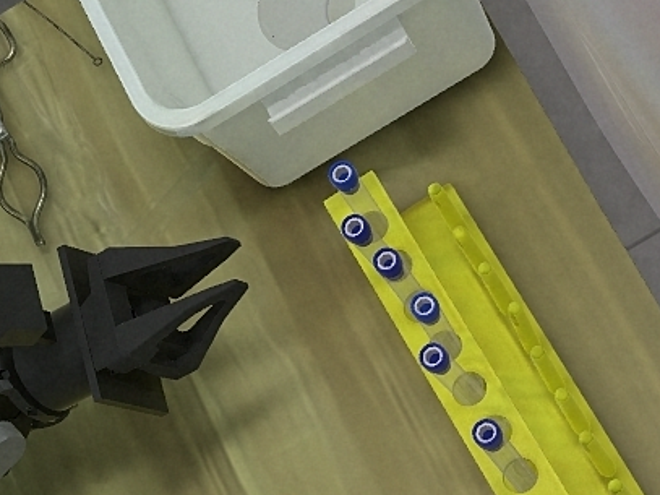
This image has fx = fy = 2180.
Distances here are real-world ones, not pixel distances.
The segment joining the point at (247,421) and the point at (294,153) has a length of 0.2 m.
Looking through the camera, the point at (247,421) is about 1.4 m away.
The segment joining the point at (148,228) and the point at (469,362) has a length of 0.3 m.
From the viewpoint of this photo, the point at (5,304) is 1.2 m away.
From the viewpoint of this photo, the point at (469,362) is 1.3 m away.
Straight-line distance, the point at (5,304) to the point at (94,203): 0.3 m.
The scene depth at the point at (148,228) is 1.5 m.
